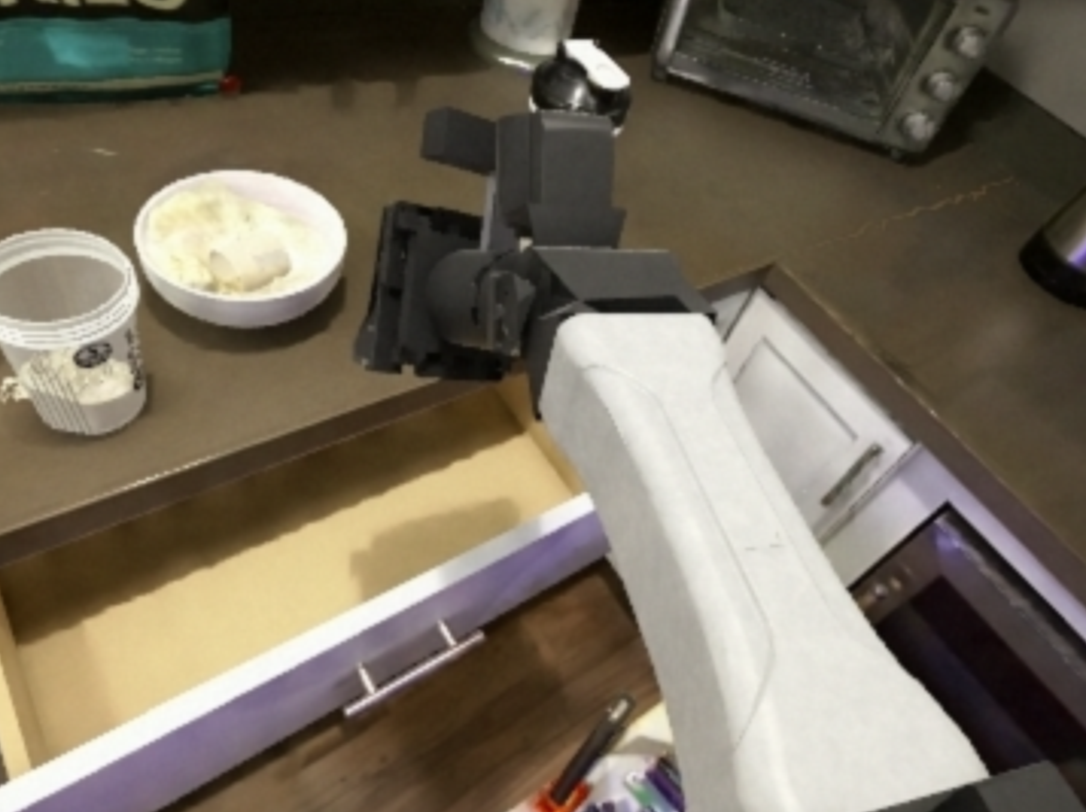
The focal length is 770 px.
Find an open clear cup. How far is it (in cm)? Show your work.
Location: (65, 314)
Edges: (15, 235), (136, 414)
Apparent size = sqrt((136 - 15)^2 + (414 - 235)^2) = 216 px
Physical size ≈ 14.7 cm
Depth = focal length * physical size / apparent size = 770 * 14.7 / 216 = 52.4 cm
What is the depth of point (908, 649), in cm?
100.5
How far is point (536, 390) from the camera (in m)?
0.315
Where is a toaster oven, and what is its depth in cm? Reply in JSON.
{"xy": [768, 1], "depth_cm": 106.7}
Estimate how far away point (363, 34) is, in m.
1.039
